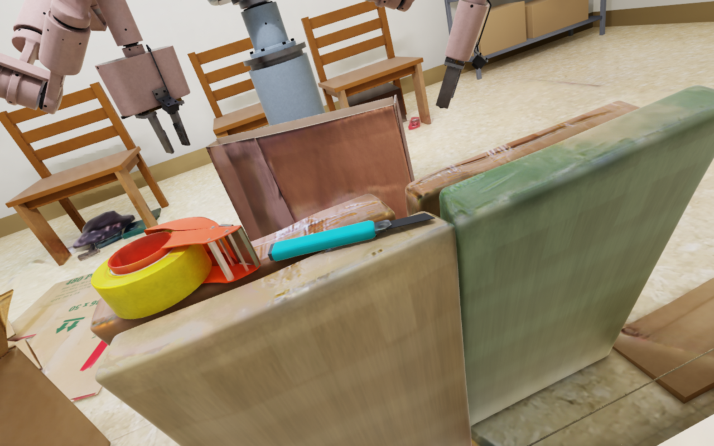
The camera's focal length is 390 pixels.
* **the green wrapped package at (x=573, y=233) camera range:** 53.5 cm
* **range the green wrapped package at (x=573, y=233) to the point at (x=631, y=286):** 31.5 cm
* **nearer to lens (the orange tape dispenser at (x=144, y=269) / the wooden chair at (x=338, y=90)):** The orange tape dispenser
* **nearest to cam (the point at (x=362, y=79)|the point at (x=259, y=39)):** The point at (x=259, y=39)
* **the point at (x=106, y=72) depth estimate:** 69.7 cm
* **distance between the orange tape dispenser at (x=144, y=269) and the point at (x=372, y=83):** 244.8 cm
* **camera range to the point at (x=372, y=83):** 265.2 cm
